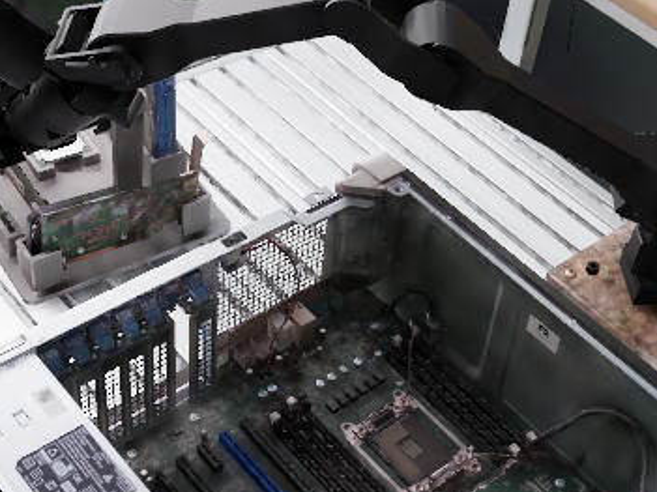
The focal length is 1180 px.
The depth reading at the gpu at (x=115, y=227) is one hundred nine centimetres.
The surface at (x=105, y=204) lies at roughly one hundred six centimetres from the camera.
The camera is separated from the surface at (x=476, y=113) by one hundred thirty-three centimetres.
